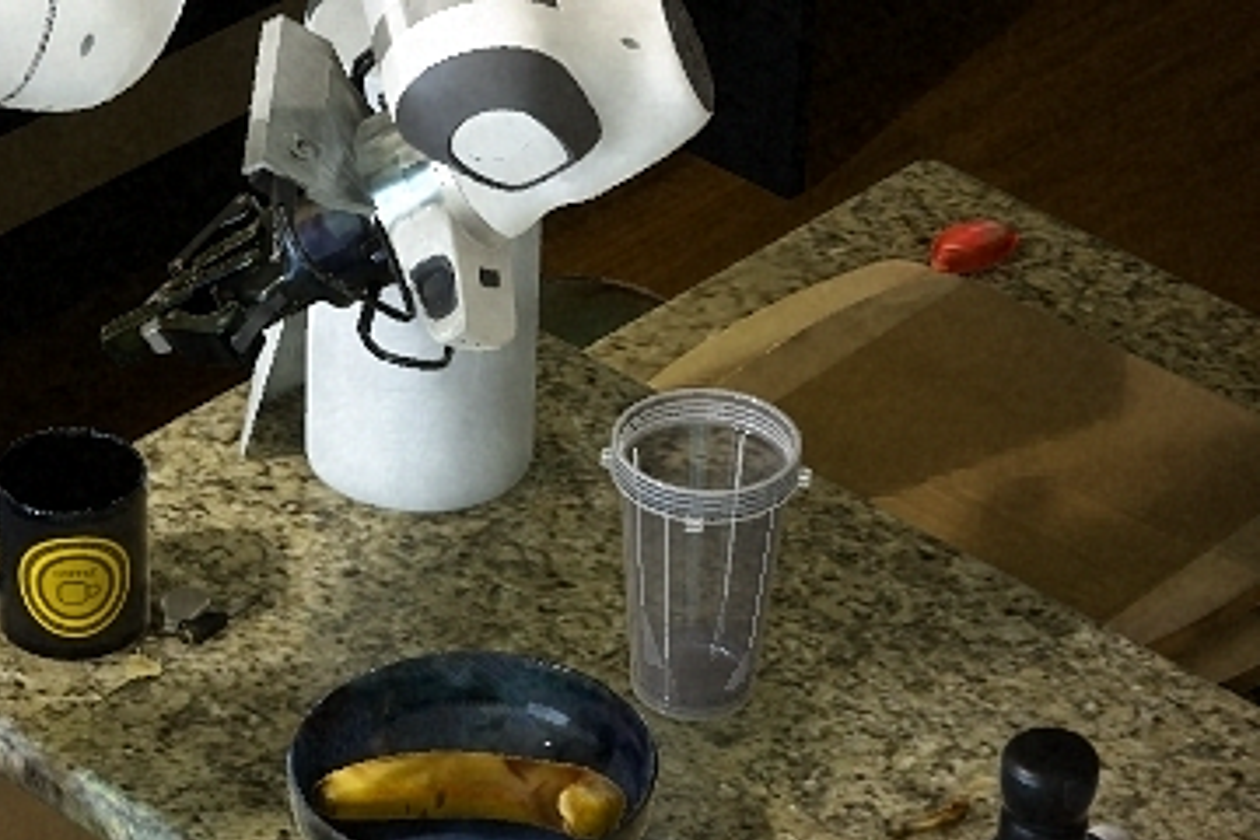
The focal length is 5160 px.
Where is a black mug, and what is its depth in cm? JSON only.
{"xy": [50, 491], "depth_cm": 280.8}
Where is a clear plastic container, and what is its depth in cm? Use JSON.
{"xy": [698, 463], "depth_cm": 273.3}
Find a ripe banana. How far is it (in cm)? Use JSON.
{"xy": [348, 796], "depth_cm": 262.1}
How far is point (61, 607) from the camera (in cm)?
275.8
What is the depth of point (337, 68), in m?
2.631
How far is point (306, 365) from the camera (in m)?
2.997
